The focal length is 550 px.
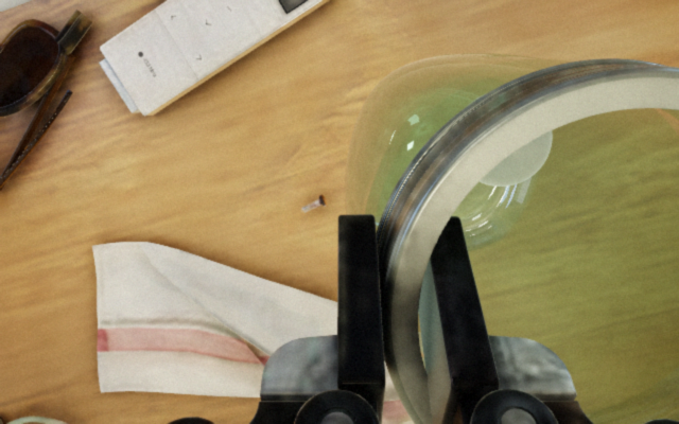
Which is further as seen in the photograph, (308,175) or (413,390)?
(308,175)

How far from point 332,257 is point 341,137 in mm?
71

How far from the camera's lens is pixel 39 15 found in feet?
1.011

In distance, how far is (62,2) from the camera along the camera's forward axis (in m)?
0.306

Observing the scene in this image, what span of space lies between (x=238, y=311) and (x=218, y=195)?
6.8 cm

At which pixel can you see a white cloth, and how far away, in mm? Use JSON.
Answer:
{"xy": [246, 317], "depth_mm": 311}

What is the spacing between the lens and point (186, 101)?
31.3cm

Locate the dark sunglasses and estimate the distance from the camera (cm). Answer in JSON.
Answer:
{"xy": [48, 64], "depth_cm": 29.8}

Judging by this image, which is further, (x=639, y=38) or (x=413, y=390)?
(x=639, y=38)

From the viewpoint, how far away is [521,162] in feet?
0.706

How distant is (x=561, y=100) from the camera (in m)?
0.091

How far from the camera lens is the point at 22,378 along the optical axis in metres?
0.358

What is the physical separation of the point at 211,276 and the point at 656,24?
0.909 feet

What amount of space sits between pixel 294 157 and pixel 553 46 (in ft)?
0.501

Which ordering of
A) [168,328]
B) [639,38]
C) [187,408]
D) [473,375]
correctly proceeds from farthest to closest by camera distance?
[187,408], [168,328], [639,38], [473,375]

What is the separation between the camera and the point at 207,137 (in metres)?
0.317

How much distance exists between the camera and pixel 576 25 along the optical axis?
0.958 ft

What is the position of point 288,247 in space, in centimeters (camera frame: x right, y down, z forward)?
(-3.1, 2.1, 32.8)

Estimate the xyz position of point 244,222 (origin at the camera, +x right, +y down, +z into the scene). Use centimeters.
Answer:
(-5.6, 0.6, 32.6)
